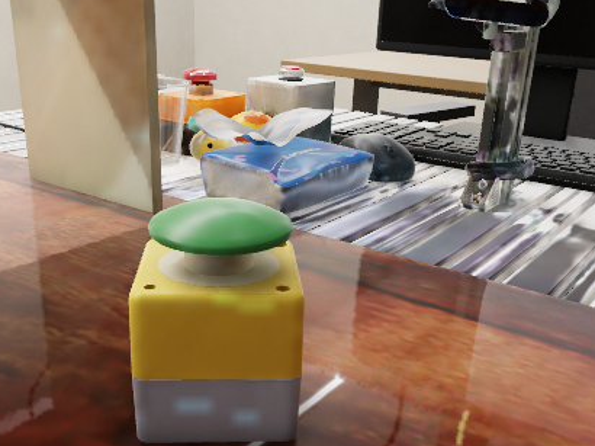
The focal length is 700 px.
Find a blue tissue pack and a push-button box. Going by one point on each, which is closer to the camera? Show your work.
Blue tissue pack: pixel (312, 173), depth: about 60.9 cm
Push-button box: pixel (219, 372), depth: about 28.0 cm
Depths: 28.0 < 60.9
Answer: push-button box
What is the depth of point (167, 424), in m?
0.288
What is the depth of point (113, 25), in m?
0.543
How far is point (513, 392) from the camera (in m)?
0.341
